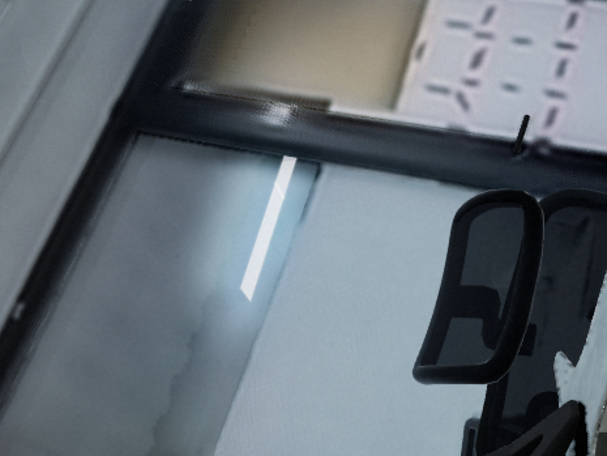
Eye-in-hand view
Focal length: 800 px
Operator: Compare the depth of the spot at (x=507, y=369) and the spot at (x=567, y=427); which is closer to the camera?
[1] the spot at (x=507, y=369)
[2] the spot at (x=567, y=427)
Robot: 2
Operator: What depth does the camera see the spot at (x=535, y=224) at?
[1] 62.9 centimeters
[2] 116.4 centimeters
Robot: 2
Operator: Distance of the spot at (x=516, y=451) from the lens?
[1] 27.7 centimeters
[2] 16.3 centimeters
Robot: 1
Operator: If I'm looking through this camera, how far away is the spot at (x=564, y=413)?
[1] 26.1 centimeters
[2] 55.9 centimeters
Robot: 1
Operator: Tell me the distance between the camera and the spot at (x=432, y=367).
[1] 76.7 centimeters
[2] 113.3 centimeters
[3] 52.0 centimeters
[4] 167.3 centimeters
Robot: 2
